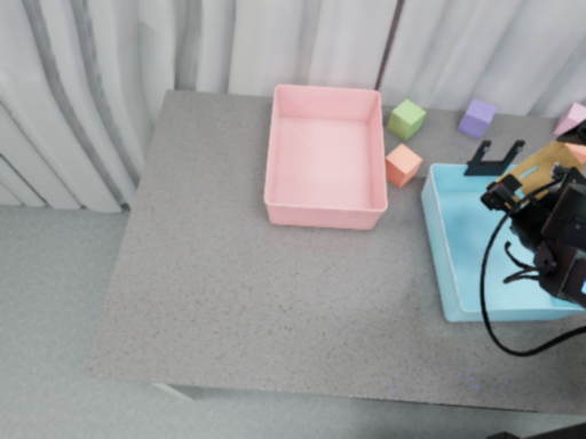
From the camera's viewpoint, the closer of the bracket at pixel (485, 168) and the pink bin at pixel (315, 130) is the bracket.
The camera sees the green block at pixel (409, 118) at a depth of 101.1 centimeters.
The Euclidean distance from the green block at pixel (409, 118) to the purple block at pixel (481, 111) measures 18.3 centimeters.
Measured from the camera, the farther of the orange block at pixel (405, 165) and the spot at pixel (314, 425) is the spot at pixel (314, 425).
